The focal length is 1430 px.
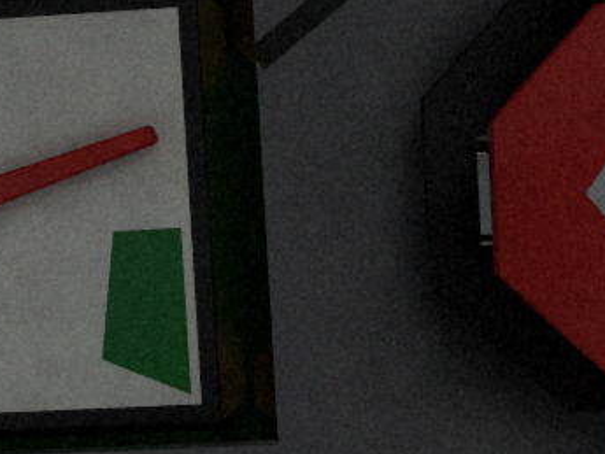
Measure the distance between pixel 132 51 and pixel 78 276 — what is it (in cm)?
2.3

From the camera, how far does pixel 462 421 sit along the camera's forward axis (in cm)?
14.0

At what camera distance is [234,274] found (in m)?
0.158

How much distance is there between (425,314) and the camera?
5.51 inches

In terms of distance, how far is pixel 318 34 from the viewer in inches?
5.53

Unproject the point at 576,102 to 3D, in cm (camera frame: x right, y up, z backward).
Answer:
(2.2, 1.0, -11.4)

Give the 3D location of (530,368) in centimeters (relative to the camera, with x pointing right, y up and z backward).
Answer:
(2.1, -1.3, -13.2)

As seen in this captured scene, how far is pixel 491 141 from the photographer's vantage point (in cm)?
11.5

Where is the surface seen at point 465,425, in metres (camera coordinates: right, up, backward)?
(0.016, -0.019, -0.140)

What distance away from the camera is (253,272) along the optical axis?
16.1 cm

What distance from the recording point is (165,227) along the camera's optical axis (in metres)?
0.146

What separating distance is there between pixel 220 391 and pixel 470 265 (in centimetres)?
3.0

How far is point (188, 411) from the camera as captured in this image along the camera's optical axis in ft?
0.479

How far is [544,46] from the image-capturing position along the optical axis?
0.430ft
